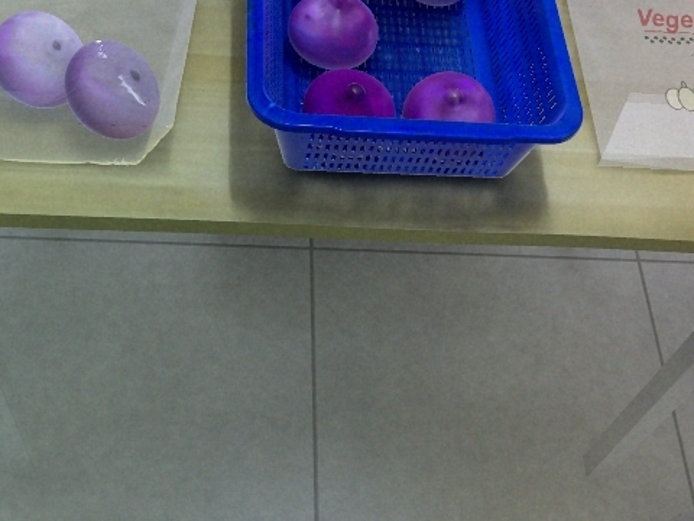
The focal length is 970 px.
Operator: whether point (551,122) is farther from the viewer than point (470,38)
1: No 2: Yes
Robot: 1
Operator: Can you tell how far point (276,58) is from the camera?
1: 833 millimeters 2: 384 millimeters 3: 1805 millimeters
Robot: 1
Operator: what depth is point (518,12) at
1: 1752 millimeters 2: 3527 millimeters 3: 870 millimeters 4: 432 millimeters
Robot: 3
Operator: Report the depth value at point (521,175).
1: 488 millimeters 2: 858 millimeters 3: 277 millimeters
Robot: 2
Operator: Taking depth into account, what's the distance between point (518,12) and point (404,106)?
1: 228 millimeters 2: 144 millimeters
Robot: 2
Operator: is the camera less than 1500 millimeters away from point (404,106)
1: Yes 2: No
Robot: 1
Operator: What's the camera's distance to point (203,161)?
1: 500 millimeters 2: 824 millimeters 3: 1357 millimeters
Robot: 2
